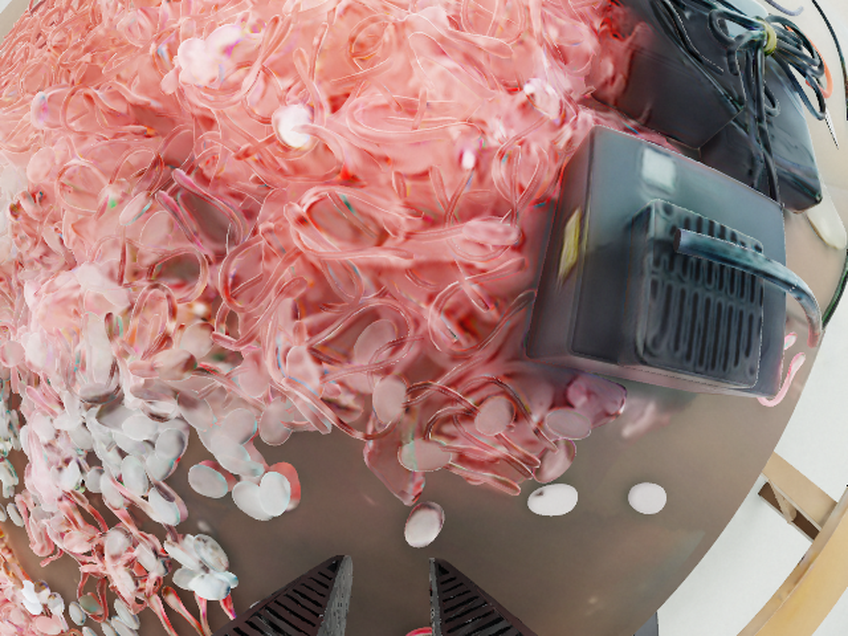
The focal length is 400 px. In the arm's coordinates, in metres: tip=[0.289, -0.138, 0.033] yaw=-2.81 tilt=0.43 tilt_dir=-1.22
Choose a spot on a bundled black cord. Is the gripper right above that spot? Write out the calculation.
Bundled black cord: pixel (761, 31)
Going straight down, the gripper lands at: (396, 532)
Offset right in the picture ≈ 0.161 m
Offset up in the picture ≈ 0.197 m
Picture right, in the arm's axes = (cos(yaw), sin(yaw)) = (cos(-2.81), sin(-2.81)) = (-0.946, -0.326)
Picture up, in the arm's axes = (-sin(yaw), cos(yaw)) = (0.326, -0.946)
Move = offset right * picture right + offset up * picture up = 0.161 * (-0.946, -0.326) + 0.197 * (0.326, -0.946) = (-0.088, -0.239) m
Target = tip + move = (0.289, -0.138) + (-0.088, -0.239) = (0.201, -0.377) m
Distance to move = sqrt((-0.088)^2 + (-0.239)^2) = 0.255 m
Lined up (within 0.02 m)? 0.255 >= 0.02, so no
